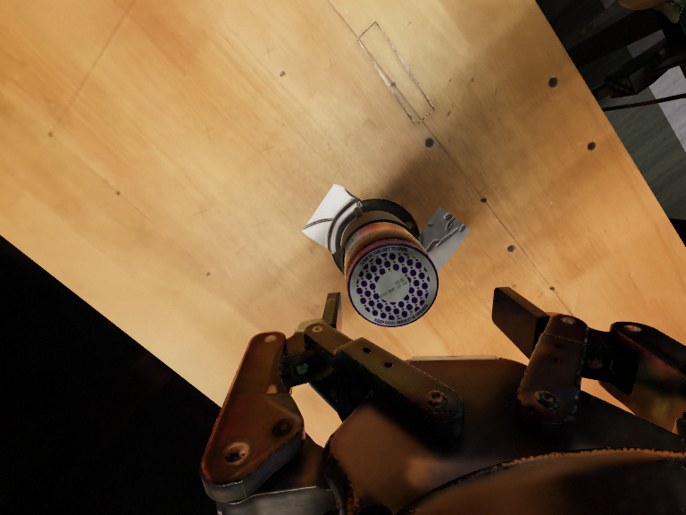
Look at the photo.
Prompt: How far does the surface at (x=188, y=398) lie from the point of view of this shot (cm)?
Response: 57.9

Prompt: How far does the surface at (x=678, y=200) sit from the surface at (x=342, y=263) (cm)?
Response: 167.8

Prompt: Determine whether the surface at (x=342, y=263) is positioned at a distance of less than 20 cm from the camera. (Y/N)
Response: N.

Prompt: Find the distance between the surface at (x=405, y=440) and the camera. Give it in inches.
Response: 2.6

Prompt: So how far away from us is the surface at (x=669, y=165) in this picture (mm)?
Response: 1103

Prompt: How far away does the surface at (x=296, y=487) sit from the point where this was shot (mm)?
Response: 62

